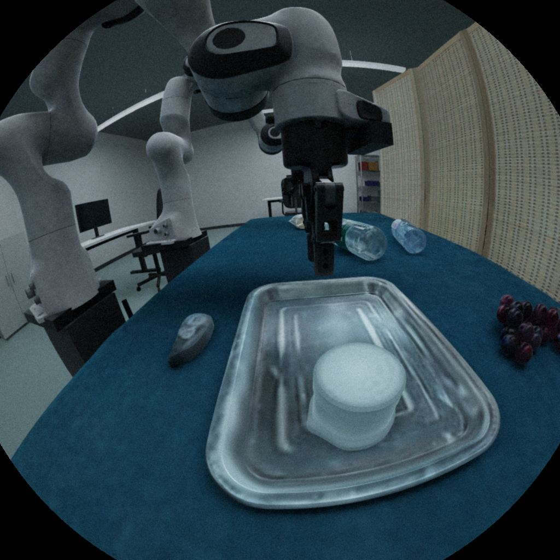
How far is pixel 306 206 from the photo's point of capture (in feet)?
0.743

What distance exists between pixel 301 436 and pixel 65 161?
569 millimetres

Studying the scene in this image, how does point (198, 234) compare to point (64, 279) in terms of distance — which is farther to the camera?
point (198, 234)

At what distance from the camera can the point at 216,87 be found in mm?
169

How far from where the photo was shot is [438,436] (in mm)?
92

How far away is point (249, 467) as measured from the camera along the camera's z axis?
0.096 m

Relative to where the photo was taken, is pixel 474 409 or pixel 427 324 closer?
pixel 474 409

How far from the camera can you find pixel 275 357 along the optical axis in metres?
0.189

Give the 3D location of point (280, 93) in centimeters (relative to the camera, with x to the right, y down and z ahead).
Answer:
(0.1, -19.4, 17.7)

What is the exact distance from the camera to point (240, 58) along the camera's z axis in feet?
0.445

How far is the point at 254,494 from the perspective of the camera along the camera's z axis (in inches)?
2.75

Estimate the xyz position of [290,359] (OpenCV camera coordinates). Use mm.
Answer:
(9, 68, 185)

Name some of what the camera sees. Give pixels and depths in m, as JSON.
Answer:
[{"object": "clear bottle", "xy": [361, 243], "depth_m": 0.377}, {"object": "small white jar", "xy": [349, 436], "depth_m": 0.097}]

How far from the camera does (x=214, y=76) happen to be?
0.495ft

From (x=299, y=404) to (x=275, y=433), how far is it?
0.028 metres

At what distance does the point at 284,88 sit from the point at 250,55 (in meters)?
0.052

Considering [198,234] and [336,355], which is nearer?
[336,355]

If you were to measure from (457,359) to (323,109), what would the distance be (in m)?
0.252
